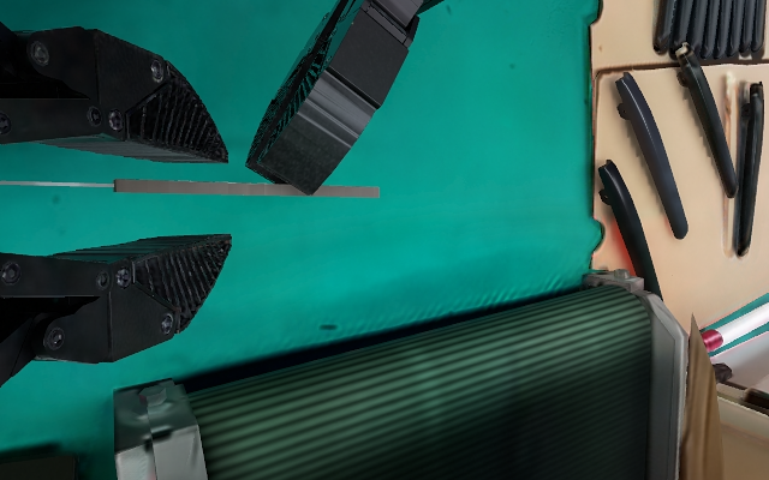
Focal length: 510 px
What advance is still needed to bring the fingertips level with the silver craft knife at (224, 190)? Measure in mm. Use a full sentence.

Measured along the approach axis, the fingertips are short of the silver craft knife at (224, 190) by 14 mm.

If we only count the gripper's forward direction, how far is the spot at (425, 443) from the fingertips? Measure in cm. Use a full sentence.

Along the tool axis, the spot at (425, 443) sits beyond the tool tip by 18.0 cm.

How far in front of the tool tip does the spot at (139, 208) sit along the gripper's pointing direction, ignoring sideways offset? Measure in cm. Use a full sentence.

Along the tool axis, the spot at (139, 208) sits beyond the tool tip by 13.6 cm.

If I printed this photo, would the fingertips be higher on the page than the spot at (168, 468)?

Yes.

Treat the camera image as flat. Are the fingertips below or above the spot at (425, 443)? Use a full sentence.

In the camera image, the fingertips are above the spot at (425, 443).

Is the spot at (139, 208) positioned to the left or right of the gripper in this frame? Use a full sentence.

Relative to my fingers, the spot at (139, 208) is on my left.

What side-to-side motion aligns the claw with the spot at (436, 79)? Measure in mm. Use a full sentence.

In the left-right direction, the spot at (436, 79) is displaced from the claw by 85 mm to the right.

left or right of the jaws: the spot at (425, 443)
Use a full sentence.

The spot at (425, 443) lies to the gripper's right.

